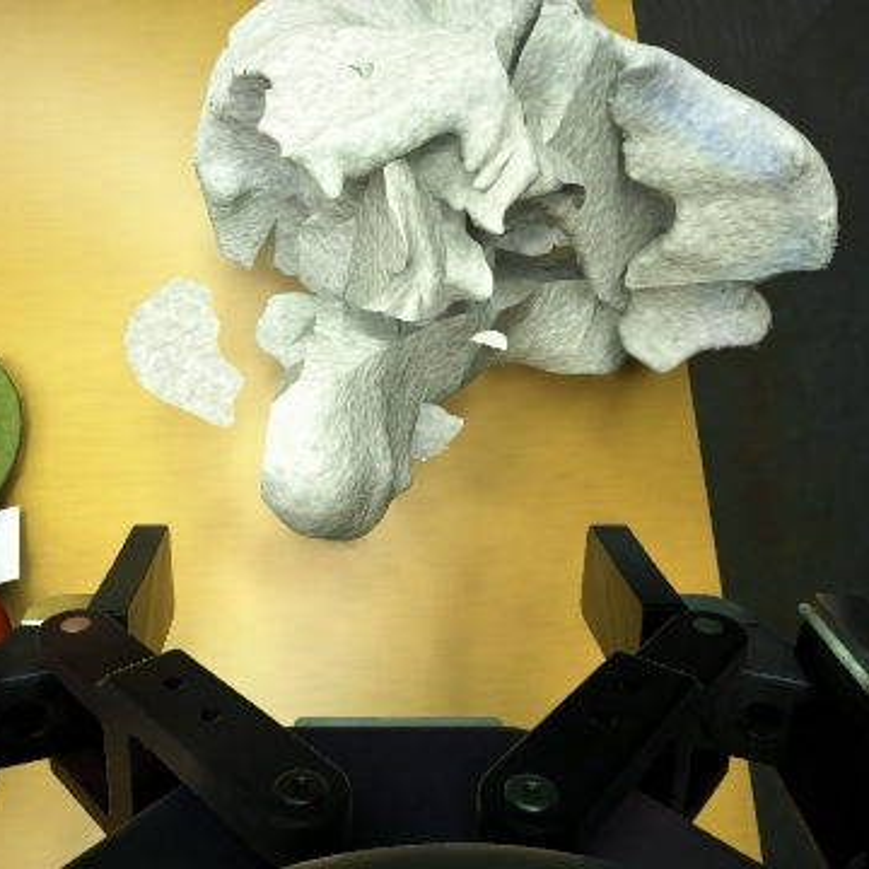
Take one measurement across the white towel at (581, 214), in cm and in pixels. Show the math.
True size ≈ 14.6 cm
Edges: (285, 275), (825, 165)
Apparent size = √((825 − 285)² + (275 − 165)²) = 551 px
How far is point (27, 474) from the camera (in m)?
0.324
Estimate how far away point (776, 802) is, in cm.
101.3
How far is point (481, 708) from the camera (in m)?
0.314
